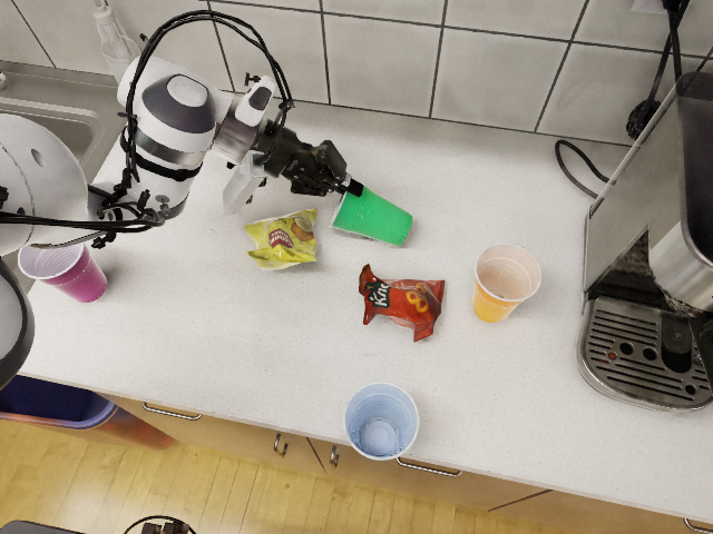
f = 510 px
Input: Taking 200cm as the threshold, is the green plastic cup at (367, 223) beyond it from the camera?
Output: no
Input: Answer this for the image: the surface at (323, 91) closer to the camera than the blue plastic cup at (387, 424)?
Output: no
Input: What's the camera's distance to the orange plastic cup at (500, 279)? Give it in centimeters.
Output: 79.0cm
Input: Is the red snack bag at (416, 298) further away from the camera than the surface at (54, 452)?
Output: no
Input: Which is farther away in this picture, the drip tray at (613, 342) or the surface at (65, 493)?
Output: the surface at (65, 493)
